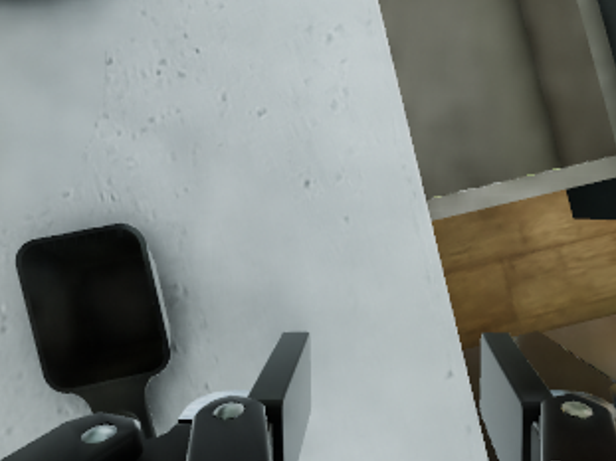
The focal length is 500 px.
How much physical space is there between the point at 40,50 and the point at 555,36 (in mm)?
285

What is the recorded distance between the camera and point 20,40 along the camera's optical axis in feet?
0.695

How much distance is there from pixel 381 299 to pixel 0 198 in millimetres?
153

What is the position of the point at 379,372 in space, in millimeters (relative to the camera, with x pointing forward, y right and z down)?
(202, 30, 55)

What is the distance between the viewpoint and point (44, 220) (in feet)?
0.700

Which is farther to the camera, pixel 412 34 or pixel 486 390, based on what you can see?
pixel 412 34

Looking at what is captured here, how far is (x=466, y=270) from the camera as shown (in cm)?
109.0

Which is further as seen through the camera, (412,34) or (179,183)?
(412,34)

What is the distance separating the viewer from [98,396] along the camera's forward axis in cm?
19.2

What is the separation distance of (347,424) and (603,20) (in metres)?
0.255

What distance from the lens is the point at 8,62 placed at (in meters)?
0.213

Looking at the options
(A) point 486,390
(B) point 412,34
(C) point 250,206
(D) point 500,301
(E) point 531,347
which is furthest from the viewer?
(D) point 500,301

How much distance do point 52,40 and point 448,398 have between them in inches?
8.37

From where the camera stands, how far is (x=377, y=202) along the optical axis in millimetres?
199

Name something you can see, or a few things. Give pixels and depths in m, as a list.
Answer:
- black handled utensil [103, 363]: 0.201 m

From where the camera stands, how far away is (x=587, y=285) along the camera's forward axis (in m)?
1.062

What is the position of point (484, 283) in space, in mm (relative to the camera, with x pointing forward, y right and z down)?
(1087, 400, 117)

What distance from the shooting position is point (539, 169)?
0.338 m
